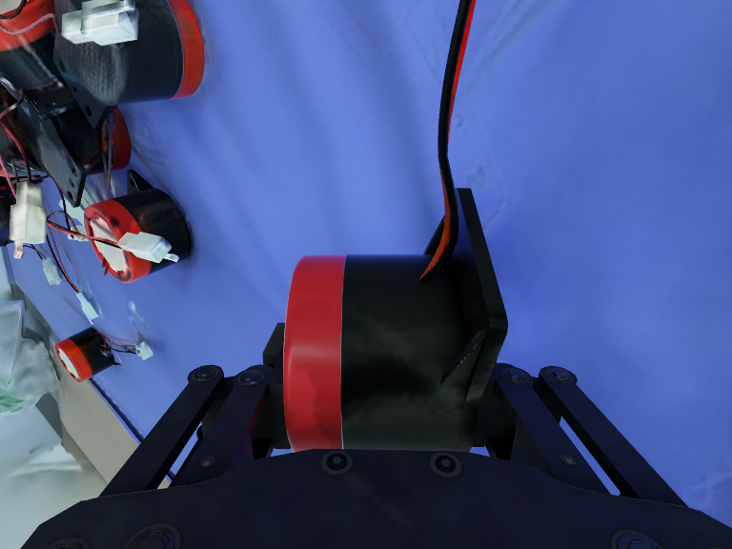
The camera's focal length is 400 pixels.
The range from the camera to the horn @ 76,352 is 17.6 inches.
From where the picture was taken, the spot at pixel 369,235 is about 7.3 inches away.
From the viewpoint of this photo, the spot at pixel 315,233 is 8.1 inches away.
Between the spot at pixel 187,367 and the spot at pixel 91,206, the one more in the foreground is the spot at pixel 91,206.
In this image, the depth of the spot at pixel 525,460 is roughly 2.9 inches.
